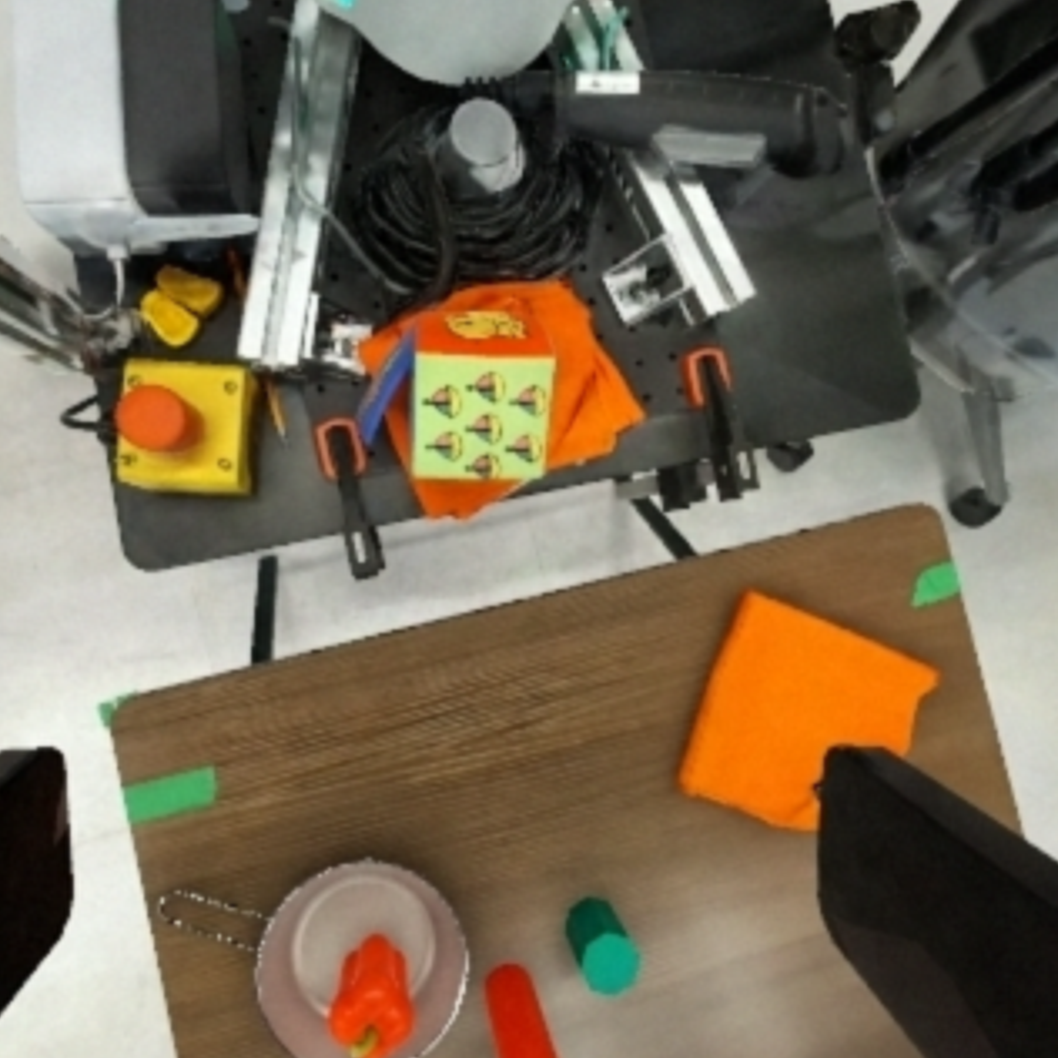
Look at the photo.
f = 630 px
### how wide would u say the yellow emergency stop box seen at (x=179, y=436) is
(Unit: cm) A rough figure will do. Leave out the unit.
10

### How far is the red-orange artificial pepper seen at (x=366, y=1032) to the yellow emergency stop box seen at (x=179, y=436), in cm? A rough figure will do. Leave out the unit.
36

### dist the orange folded cloth seen at (x=811, y=681) to the grey cylinder seen at (x=487, y=128), in cm? A rough figure will do. Leave out the unit.
43

